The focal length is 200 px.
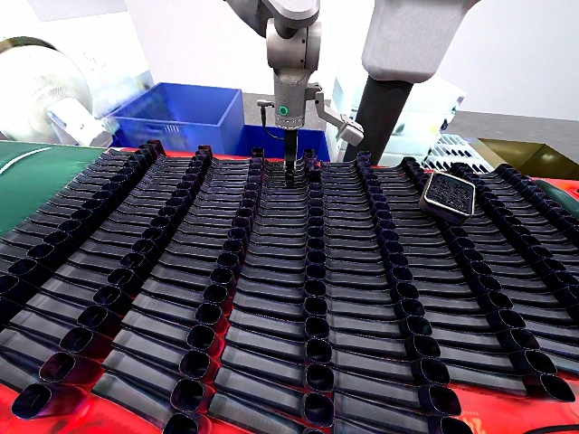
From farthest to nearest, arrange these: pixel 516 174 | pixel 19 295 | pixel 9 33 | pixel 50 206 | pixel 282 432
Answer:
pixel 9 33 > pixel 516 174 > pixel 50 206 > pixel 19 295 > pixel 282 432

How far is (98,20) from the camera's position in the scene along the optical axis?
1.005 m

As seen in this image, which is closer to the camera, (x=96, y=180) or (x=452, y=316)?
(x=452, y=316)

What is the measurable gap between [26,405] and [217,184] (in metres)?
0.401

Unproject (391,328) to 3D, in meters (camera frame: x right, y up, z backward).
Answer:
(0.149, -0.163, -0.300)

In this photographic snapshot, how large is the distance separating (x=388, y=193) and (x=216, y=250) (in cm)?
42.2

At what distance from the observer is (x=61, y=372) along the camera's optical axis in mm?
241

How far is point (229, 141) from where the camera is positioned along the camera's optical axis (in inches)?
50.18

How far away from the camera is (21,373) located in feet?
0.790

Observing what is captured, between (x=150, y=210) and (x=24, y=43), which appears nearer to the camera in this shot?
(x=150, y=210)

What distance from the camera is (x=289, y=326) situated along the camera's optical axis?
29.2 cm

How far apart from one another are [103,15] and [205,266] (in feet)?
4.985

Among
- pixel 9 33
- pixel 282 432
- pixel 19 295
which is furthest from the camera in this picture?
pixel 9 33

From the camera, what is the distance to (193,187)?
1.430ft

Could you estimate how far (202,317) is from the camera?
281mm

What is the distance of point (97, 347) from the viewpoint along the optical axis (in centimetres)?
25.0

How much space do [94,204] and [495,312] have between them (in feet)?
2.303

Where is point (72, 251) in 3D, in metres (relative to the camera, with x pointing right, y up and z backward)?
(-0.360, -0.058, -0.341)

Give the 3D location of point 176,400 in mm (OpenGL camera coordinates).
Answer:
(-122, -198, -221)

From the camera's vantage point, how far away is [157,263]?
0.349 m

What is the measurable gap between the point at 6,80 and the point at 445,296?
1.135 meters

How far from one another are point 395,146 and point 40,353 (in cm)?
133.4

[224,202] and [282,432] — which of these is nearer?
[282,432]
